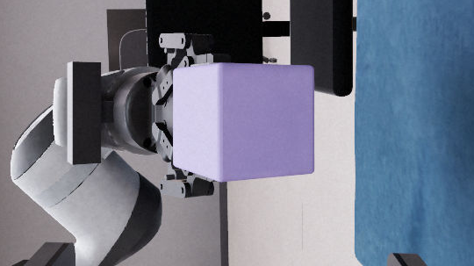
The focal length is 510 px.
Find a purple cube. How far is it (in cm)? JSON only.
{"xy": [218, 100], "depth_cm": 29.5}
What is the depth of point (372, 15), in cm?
78.3
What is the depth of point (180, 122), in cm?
34.5
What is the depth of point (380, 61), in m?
0.764
